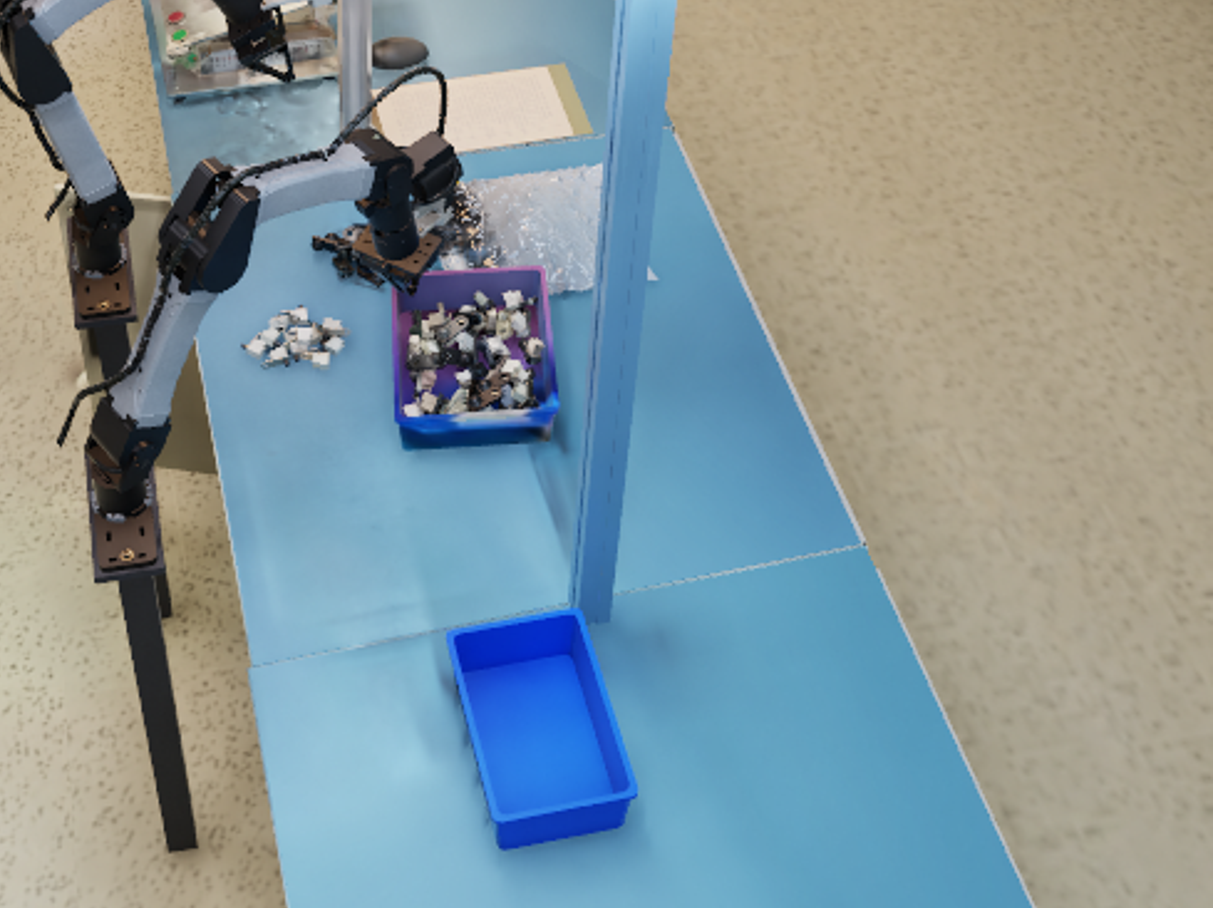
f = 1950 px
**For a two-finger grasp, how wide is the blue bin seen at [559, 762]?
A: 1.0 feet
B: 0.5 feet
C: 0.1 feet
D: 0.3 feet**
B

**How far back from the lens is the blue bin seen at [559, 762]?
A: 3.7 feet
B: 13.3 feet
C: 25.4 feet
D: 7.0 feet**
D

